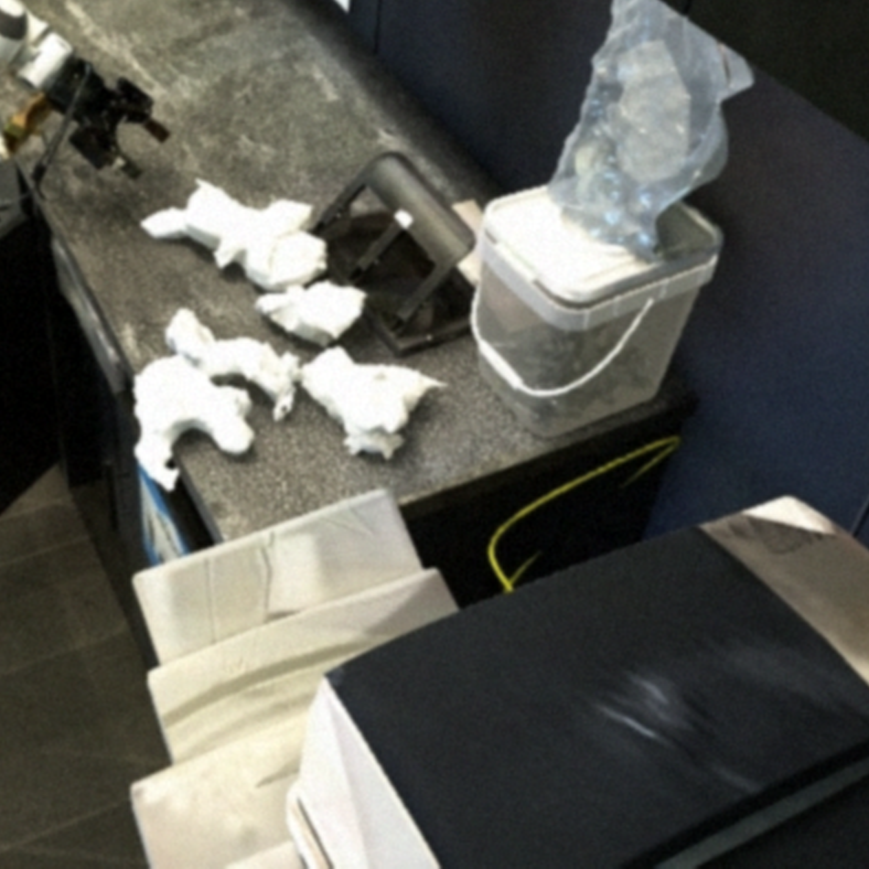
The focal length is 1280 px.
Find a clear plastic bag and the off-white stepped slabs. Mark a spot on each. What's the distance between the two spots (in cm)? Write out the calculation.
Clear plastic bag: at (607, 168), depth ≈ 140.6 cm
Off-white stepped slabs: at (327, 550), depth ≈ 135.7 cm
Gap in the image plane ≈ 51.2 cm
Depth gap = 140.6 − 135.7 = 4.9 cm
Distance = √(gap in the image plane² + depth gap²) = √(51.2² + 4.9²) = 51.4 cm
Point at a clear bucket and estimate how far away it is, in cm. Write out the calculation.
Location: (616, 362)
Edge pixels: (472, 324), (672, 352)
Size in the image = √((672 − 472)² + (352 − 324)²) = 202 px
Actual size ≈ 24.2 cm
Depth = focal length × actual size / size in the image = 1280 × 24.2 / 202 = 153.3 cm
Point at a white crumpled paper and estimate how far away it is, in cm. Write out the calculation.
Location: (206, 219)
Edge pixels: (150, 216), (326, 256)
Size in the image = √((326 − 150)² + (256 − 216)²) = 180 px
Actual size ≈ 26.4 cm
Depth = focal length × actual size / size in the image = 1280 × 26.4 / 180 = 187.7 cm
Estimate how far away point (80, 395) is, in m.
2.424
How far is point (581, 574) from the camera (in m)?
1.004
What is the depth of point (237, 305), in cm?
170.9
